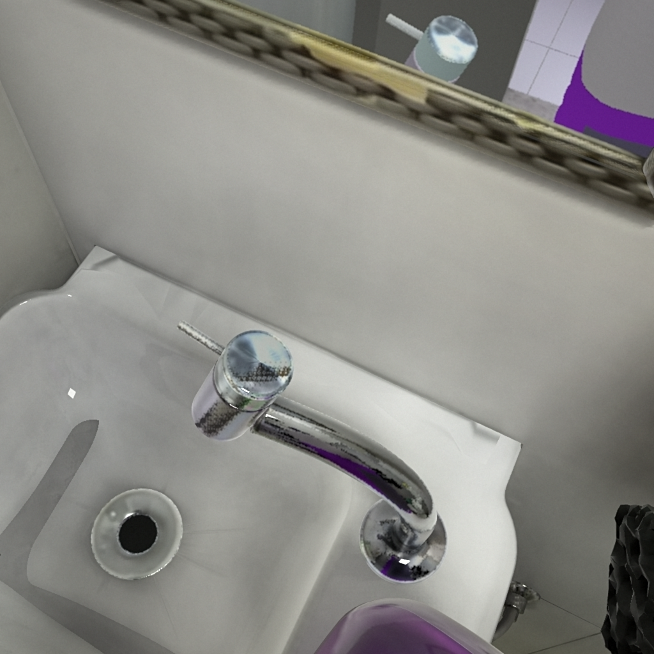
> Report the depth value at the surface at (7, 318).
550 mm
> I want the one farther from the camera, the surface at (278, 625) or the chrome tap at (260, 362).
The surface at (278, 625)
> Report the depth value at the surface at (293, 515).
571 mm
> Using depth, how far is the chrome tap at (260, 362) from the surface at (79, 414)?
358 mm
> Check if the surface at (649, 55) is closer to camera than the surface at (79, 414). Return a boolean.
True
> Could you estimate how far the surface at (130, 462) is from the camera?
598 mm
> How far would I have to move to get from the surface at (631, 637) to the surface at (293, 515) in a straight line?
496 mm
